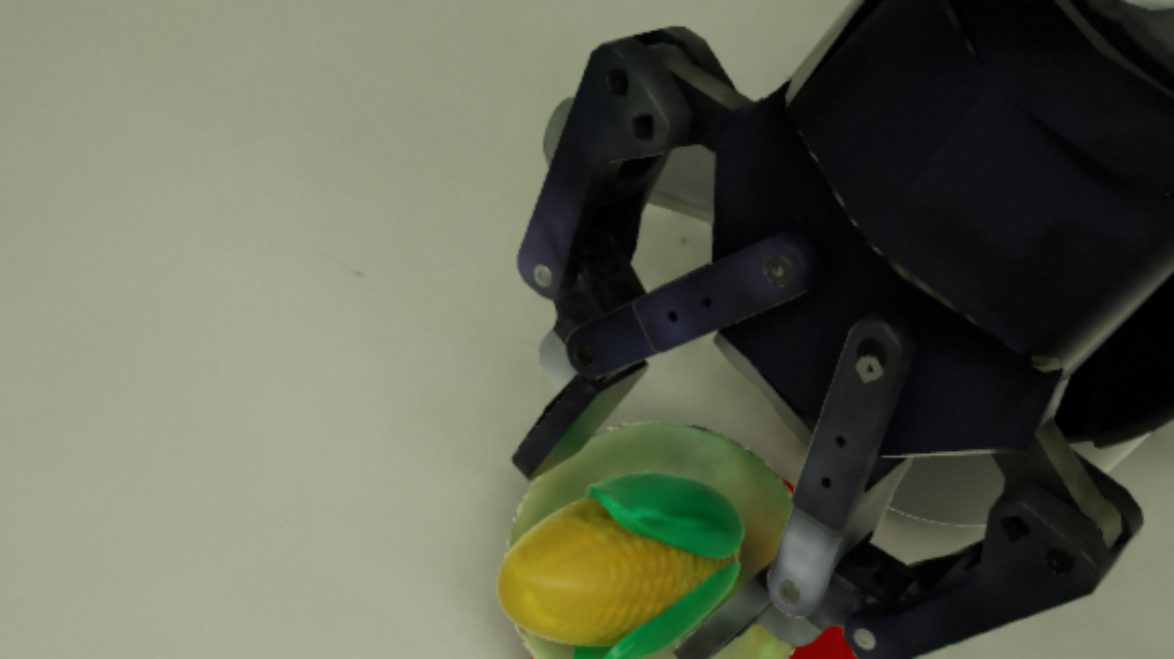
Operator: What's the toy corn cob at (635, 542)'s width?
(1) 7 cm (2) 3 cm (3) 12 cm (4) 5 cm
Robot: (4) 5 cm
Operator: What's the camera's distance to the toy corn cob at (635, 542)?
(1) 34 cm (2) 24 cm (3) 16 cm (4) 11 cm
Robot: (1) 34 cm
